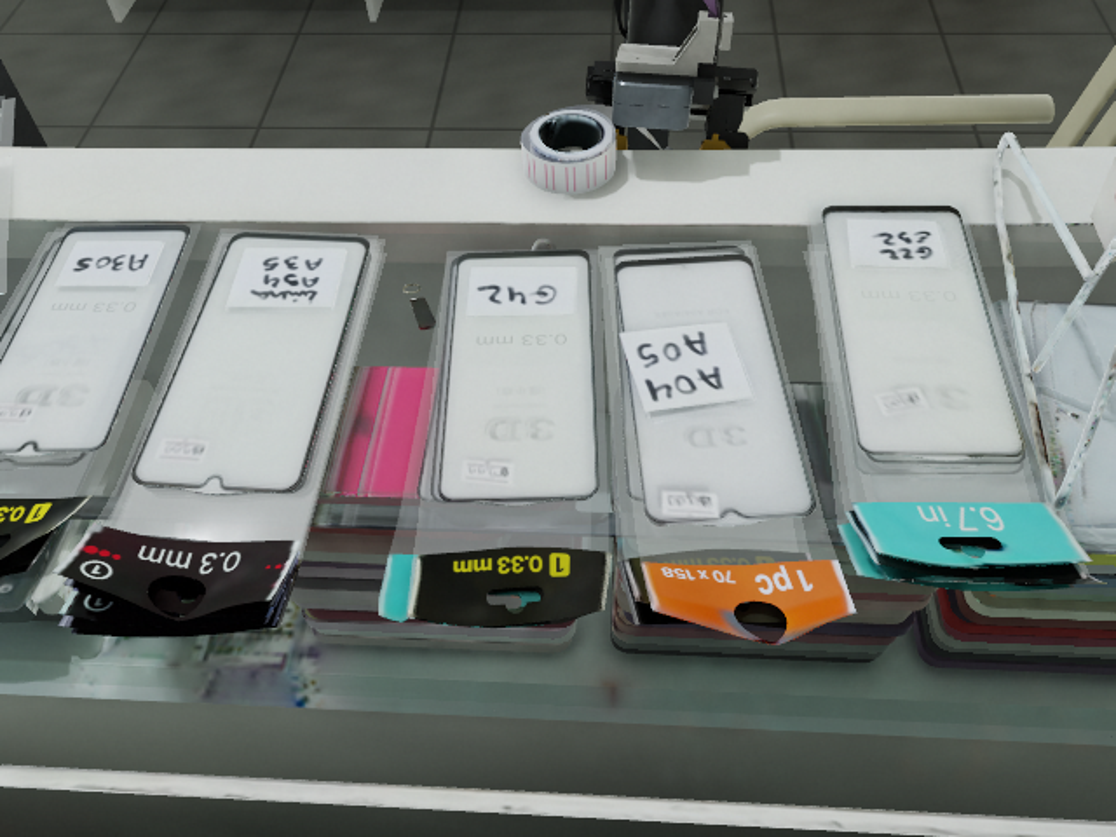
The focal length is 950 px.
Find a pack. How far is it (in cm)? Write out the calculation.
Location: (708, 307)
Opposite edges: (628, 469), (800, 421)
Size in the image = √((800 - 628)² + (469 - 421)²) = 179 px
Real size ≈ 8.2 cm
Distance = focal length · real size / size in the image = 950 · 8.2 / 179 = 43.5 cm
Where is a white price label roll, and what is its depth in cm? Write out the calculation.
Location: (600, 129)
Opposite edges: (521, 149), (615, 149)
Size in the image = 615 - 521 = 94 px
Real size ≈ 5.1 cm
Distance = focal length · real size / size in the image = 950 · 5.1 / 94 = 51.5 cm
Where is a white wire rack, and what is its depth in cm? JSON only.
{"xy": [1036, 424], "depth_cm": 42.2}
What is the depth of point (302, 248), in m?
0.49
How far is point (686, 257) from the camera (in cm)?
50.0
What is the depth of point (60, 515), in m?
0.41
